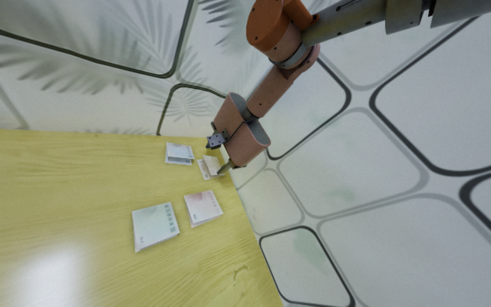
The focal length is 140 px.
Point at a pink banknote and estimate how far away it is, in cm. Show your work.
Position in the image: (199, 206)
Edges: (200, 191), (207, 221)
Size in the image = √((207 − 200)² + (221 − 191)²) = 31 px
True size ≈ 7.4 cm
Depth = focal length × true size / size in the image = 140 × 7.4 / 31 = 33.4 cm
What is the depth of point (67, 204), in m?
0.233
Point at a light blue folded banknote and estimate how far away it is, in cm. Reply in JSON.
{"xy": [186, 152], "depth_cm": 39.8}
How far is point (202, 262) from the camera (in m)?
0.292
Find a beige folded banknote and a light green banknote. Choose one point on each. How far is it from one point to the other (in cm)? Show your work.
Beige folded banknote: at (209, 166), depth ≈ 40.4 cm
Light green banknote: at (153, 227), depth ≈ 26.8 cm
Gap in the image plane ≈ 12.5 cm
Depth gap = 40.4 − 26.8 = 13.6 cm
Straight-line distance = √(gap in the image plane² + depth gap²) = √(12.5² + 13.6²) = 18.5 cm
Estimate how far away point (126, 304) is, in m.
0.211
